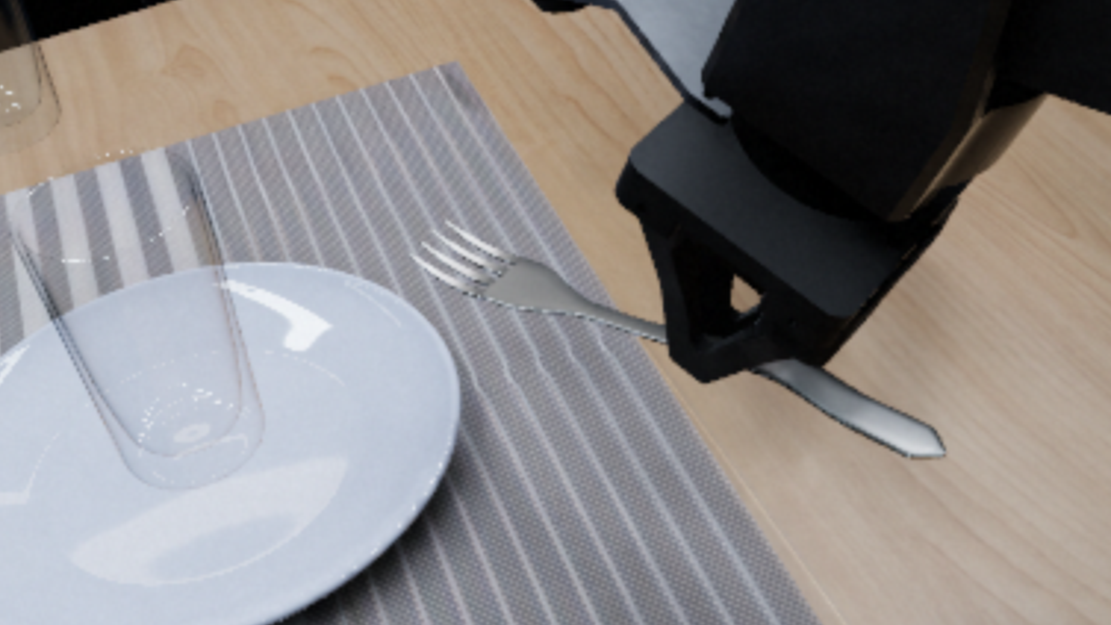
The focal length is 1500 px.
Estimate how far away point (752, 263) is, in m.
0.347
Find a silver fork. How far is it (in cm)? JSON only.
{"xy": [555, 296], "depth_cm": 48.8}
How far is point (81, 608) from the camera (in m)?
0.510
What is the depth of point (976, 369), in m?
0.539
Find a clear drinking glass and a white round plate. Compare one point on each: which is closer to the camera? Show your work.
Clear drinking glass: pixel (131, 346), depth ≈ 49.2 cm
White round plate: pixel (363, 452), depth ≈ 54.8 cm
Depths: 49.2 < 54.8
Answer: clear drinking glass
